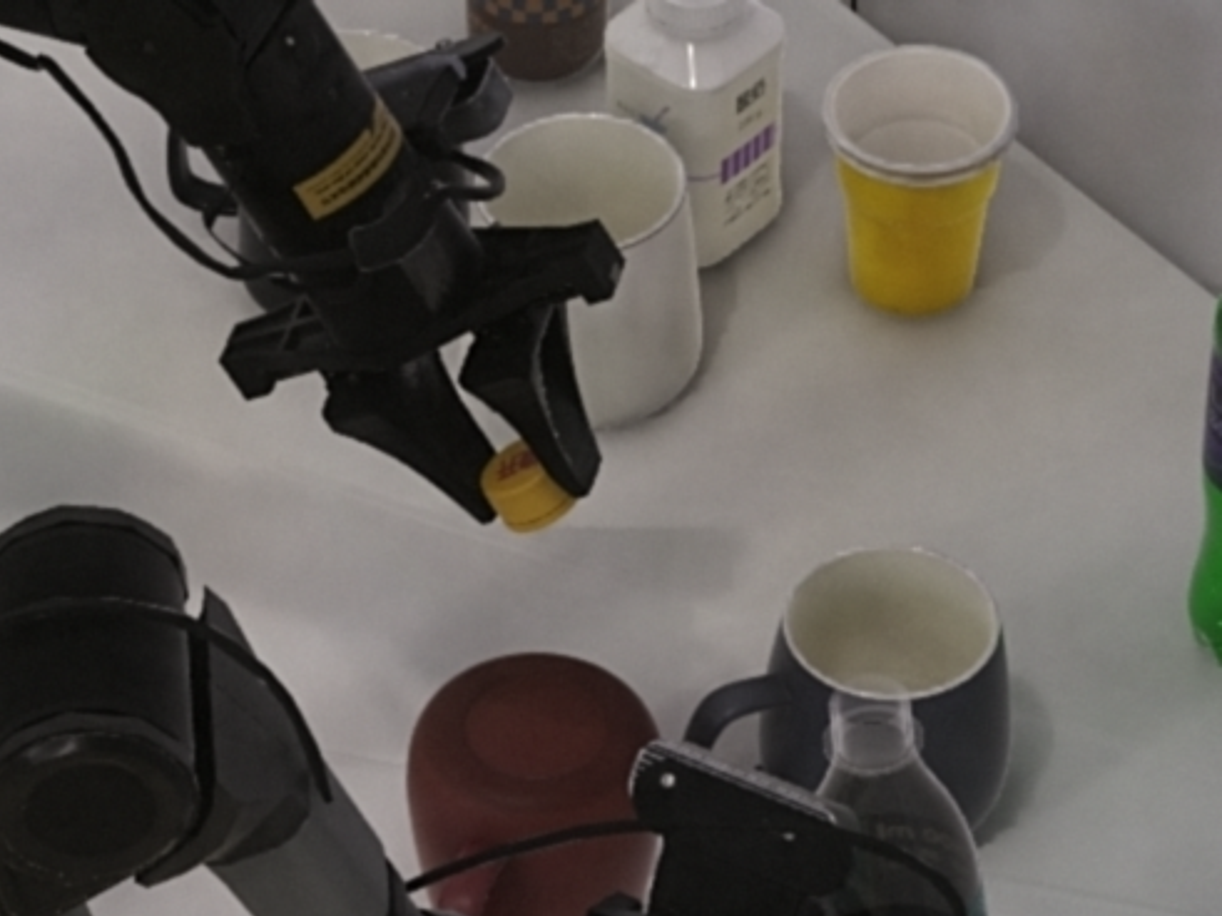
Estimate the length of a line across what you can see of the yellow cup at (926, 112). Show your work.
Real size ≈ 7.5 cm
Opposite edges: (823, 112), (1017, 112)
Size in pixels = 1017 − 823 = 194 px
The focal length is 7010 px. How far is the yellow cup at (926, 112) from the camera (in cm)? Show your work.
Depth = focal length × real size ÷ size in pixels = 7010 × 7.5 ÷ 194 = 271.0 cm
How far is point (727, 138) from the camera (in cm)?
273.9
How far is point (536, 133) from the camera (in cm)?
271.4
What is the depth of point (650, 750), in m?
2.211
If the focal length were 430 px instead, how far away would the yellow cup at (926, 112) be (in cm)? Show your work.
Depth = focal length × real size ÷ size in pixels = 430 × 7.5 ÷ 194 = 16.6 cm
